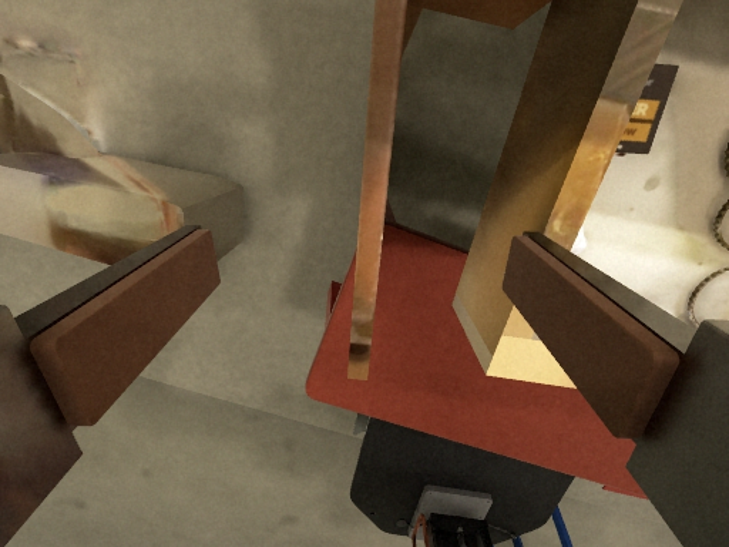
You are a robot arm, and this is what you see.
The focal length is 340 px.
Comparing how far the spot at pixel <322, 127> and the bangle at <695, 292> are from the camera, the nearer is the bangle at <695, 292>.
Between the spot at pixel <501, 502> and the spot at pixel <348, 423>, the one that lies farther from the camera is the spot at pixel <348, 423>.
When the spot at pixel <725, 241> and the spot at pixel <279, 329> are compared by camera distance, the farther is the spot at pixel <279, 329>.
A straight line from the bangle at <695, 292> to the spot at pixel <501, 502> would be 79.3 centimetres long.
